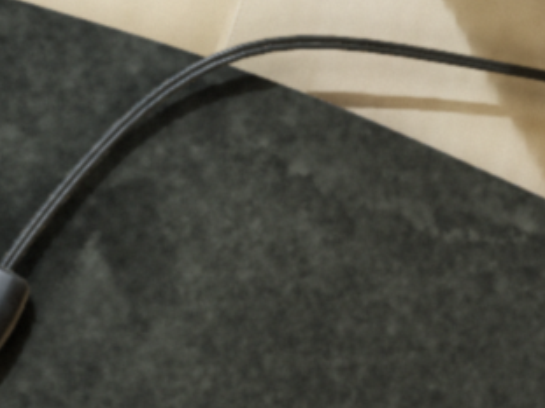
The black cable at (72, 181) is at a depth of 0.363 m.
From the lens, the surface at (155, 79) is about 0.377 m away.
From the lens, the surface at (65, 225) is about 0.367 m away.
